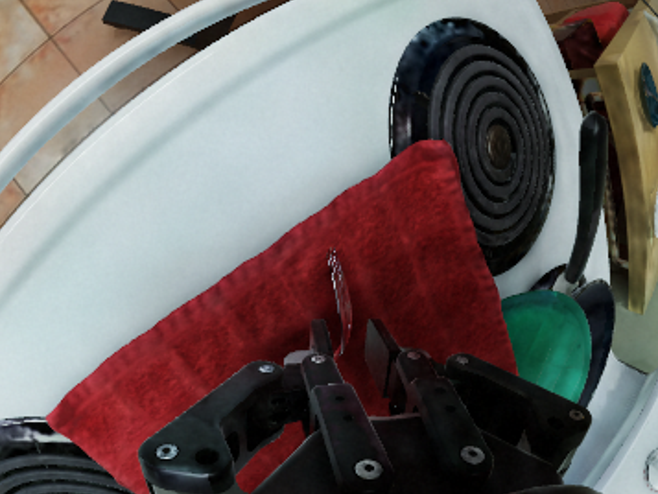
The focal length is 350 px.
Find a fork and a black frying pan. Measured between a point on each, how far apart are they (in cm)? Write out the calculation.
Fork: pixel (341, 308), depth: about 16.5 cm
Black frying pan: pixel (596, 292), depth: about 25.3 cm
Difference in the image plane: about 28.7 cm
Depth difference = 25.3 - 16.5 = 8.8 cm
Total distance = sqrt(difference in the image plane^2 + depth difference^2) = sqrt(28.7^2 + 8.8^2) = 30.0 cm
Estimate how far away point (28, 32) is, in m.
0.70
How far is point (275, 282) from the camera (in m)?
0.17
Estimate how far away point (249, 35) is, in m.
0.14
